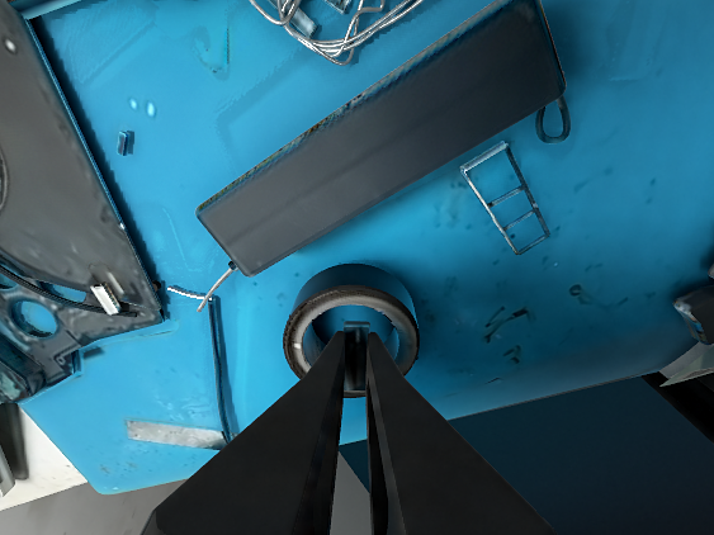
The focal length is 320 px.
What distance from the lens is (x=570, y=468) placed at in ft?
4.259

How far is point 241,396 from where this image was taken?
157 mm

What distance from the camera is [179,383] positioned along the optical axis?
0.509ft

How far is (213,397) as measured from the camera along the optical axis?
0.519 ft

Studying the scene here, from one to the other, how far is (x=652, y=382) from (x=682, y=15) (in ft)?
1.748

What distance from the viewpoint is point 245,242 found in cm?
8.7

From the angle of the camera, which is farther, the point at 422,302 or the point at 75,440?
the point at 75,440

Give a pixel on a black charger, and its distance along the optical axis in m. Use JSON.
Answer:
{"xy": [359, 169], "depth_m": 0.079}

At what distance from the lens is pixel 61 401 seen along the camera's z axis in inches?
6.39

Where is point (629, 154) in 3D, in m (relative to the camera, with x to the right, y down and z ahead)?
(0.090, -0.038, 0.108)

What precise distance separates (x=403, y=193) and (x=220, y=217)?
2.47 inches

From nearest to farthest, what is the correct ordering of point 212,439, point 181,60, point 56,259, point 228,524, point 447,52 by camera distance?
point 228,524
point 447,52
point 181,60
point 56,259
point 212,439

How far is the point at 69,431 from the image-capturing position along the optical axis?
17.2 cm

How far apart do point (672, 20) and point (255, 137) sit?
12.9cm

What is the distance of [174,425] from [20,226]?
11.5 cm

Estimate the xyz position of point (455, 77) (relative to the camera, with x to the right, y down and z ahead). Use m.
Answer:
(0.021, -0.041, 0.070)

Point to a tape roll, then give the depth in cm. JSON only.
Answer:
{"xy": [324, 285], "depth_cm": 11.2}

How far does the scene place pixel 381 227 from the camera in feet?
0.395

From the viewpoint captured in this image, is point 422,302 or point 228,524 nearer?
point 228,524
